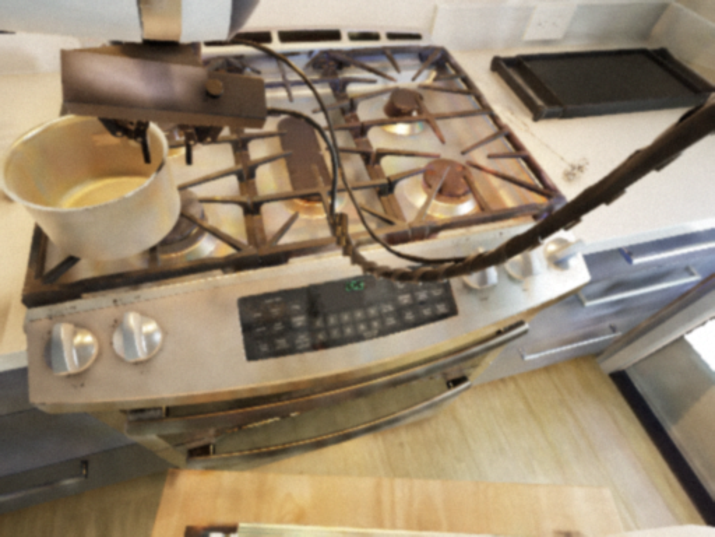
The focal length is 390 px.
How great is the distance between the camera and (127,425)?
0.548 meters

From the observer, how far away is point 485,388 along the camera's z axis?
142.1 centimetres

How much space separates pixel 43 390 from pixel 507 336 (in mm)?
663

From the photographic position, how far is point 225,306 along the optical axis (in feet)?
1.631

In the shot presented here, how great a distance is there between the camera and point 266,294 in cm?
51.4

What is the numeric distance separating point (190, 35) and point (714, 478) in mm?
1800

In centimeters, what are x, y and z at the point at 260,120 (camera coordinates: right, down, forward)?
(-8.0, -12.1, 32.3)

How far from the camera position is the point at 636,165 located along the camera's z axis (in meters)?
0.139

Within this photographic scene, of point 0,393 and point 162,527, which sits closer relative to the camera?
point 162,527

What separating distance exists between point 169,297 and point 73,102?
0.877ft

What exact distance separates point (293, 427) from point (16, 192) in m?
0.699

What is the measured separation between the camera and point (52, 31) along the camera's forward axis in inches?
7.84

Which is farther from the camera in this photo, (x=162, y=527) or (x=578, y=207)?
(x=162, y=527)

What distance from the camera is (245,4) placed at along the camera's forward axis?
216mm

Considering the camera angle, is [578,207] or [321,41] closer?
[578,207]

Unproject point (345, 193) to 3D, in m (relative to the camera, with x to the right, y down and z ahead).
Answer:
(-0.021, -0.133, 0.699)

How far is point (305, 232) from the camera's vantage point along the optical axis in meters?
0.641

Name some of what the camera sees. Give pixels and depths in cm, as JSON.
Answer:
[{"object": "drawer", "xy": [507, 361], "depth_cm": 121.8}, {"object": "range knob", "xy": [69, 347], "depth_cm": 42.9}]
